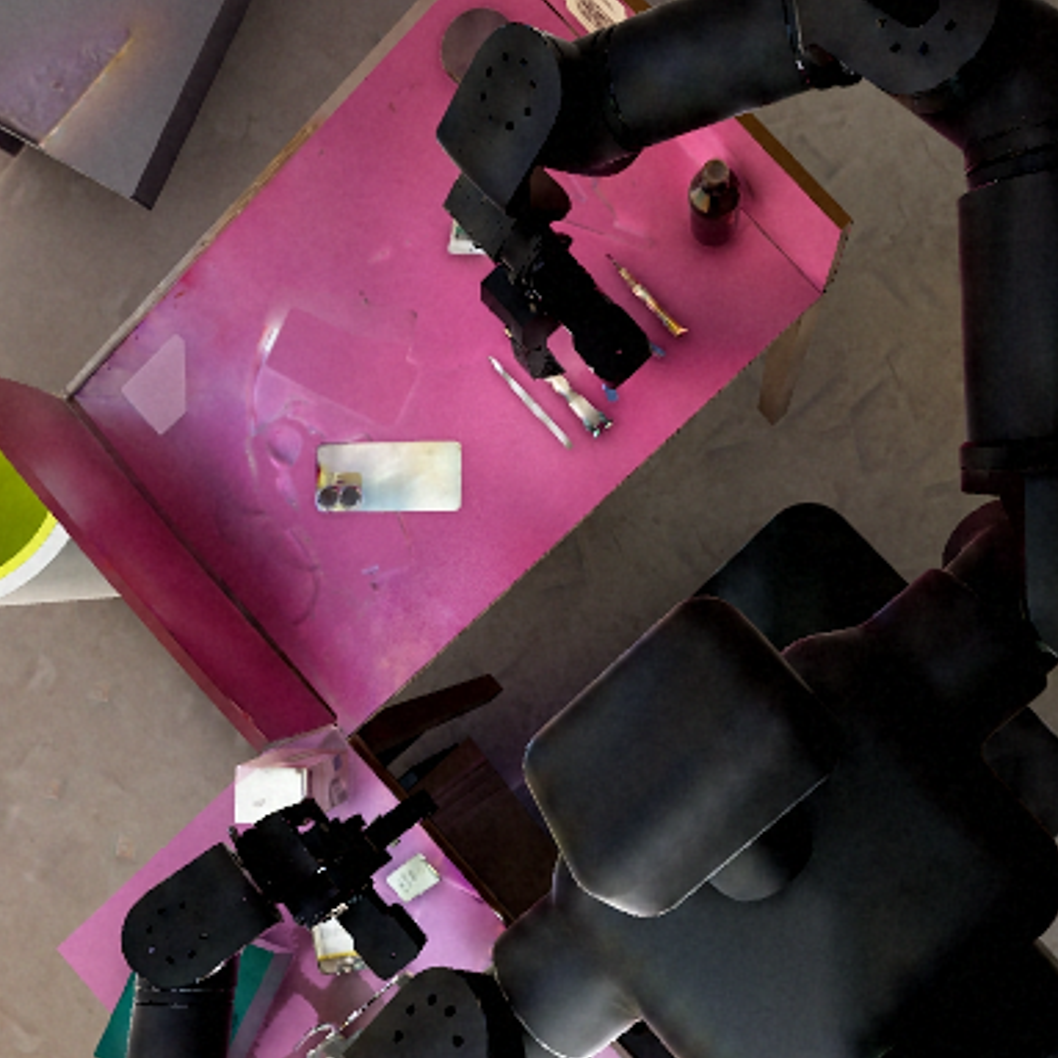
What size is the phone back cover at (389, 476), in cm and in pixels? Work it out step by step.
Actual size ≈ 16.6 cm
Endpoints: (314, 476), (461, 476)
Apparent size = 461 - 314 = 147 px
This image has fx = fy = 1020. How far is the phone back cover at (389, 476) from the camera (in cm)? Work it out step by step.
Depth = focal length × actual size / apparent size = 1020 × 16.6 / 147 = 115.2 cm
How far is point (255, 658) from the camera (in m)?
1.094
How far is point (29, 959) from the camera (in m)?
2.158
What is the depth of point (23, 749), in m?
2.129
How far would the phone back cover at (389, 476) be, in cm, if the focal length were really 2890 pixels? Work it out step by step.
Depth = focal length × actual size / apparent size = 2890 × 16.6 / 147 = 326.4 cm
